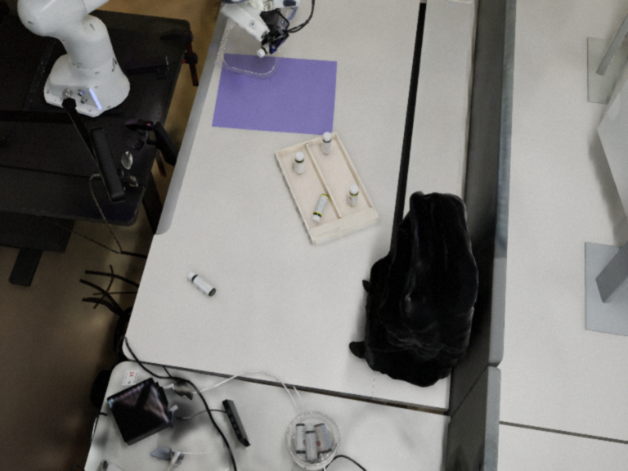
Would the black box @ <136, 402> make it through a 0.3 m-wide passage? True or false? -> true
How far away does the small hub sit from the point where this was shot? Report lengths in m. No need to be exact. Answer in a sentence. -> The distance between the camera and the small hub comes out to 1.7 m.
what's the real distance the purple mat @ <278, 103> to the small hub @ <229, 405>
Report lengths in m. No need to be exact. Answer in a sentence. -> distance from the purple mat @ <278, 103> to the small hub @ <229, 405> is roughly 0.9 m
